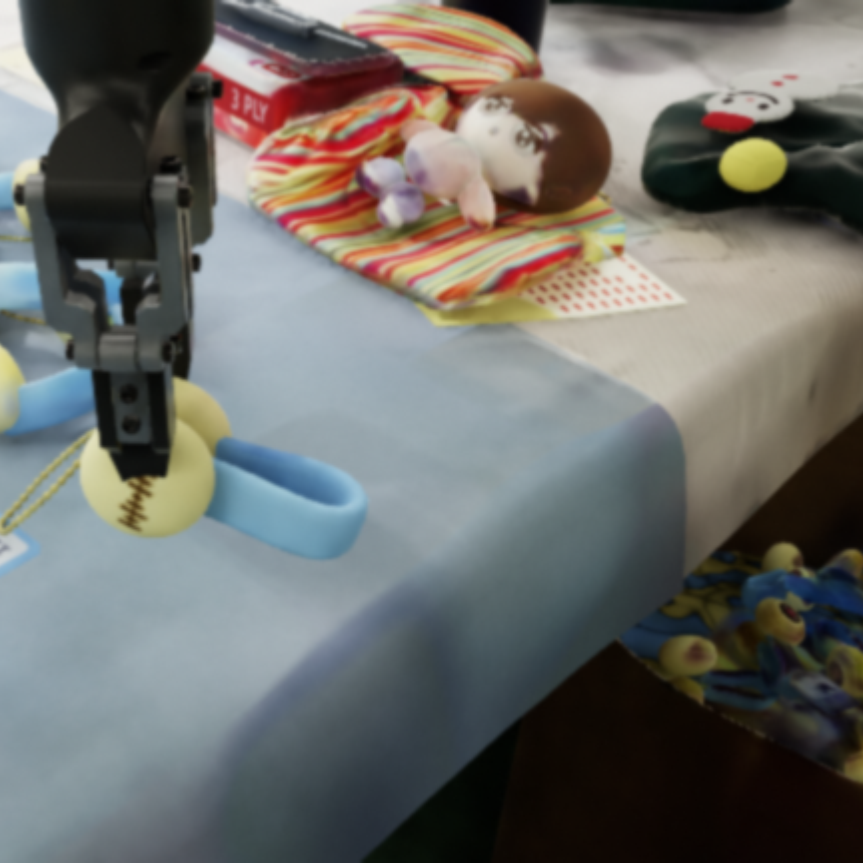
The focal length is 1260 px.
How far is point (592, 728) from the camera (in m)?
0.954
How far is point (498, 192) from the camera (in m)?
0.767
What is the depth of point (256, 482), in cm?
38.6
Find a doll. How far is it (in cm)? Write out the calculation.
Pixel: (500, 138)
Edge pixels: (361, 188), (607, 129)
Size in the image = sqrt((607 - 361)**2 + (188 - 129)**2) = 253 px
Physical size ~ 15.6 cm
Depth = focal length * physical size / size in the image = 1260 * 15.6 / 253 = 77.7 cm
